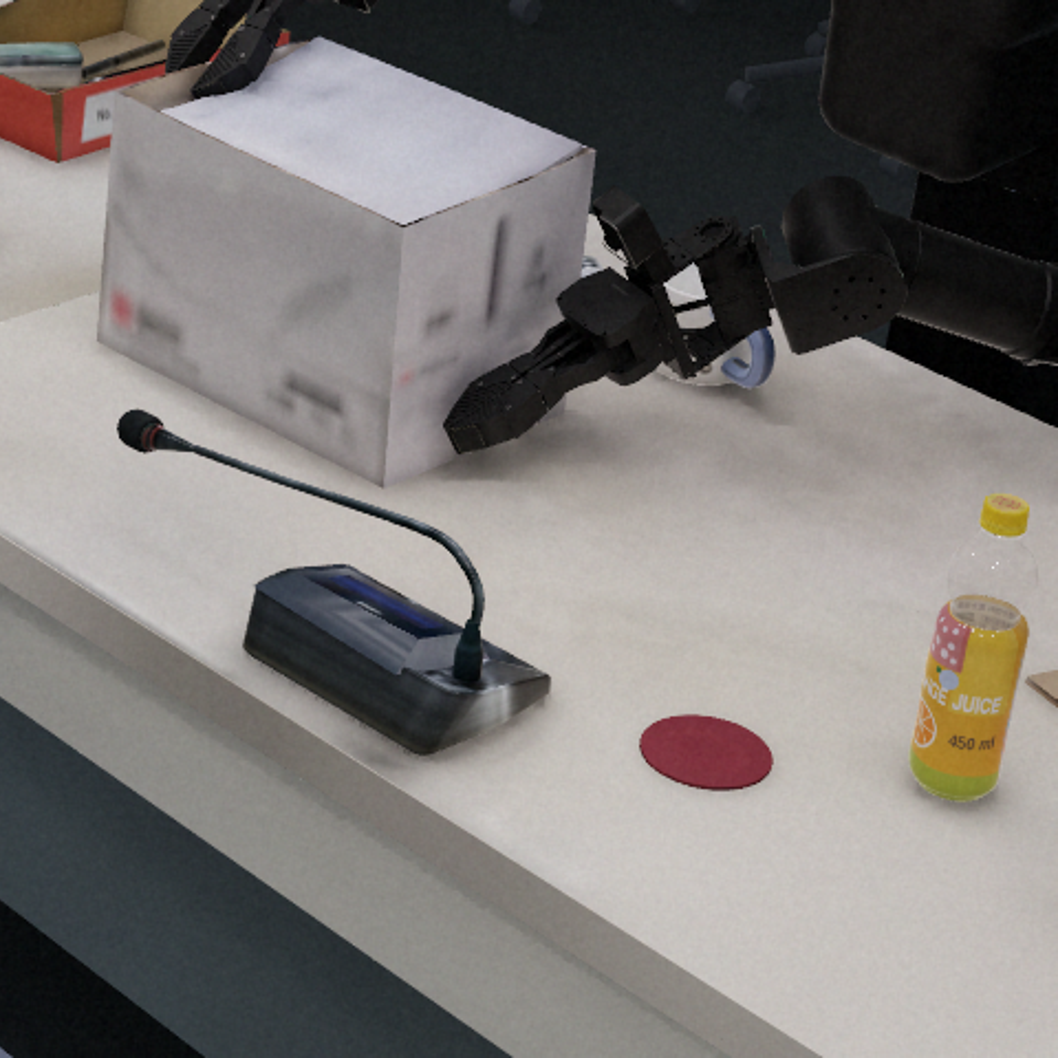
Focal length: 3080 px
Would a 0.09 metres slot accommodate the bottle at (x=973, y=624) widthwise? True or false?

true

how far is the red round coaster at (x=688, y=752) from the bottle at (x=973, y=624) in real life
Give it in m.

Just about 0.21 metres.

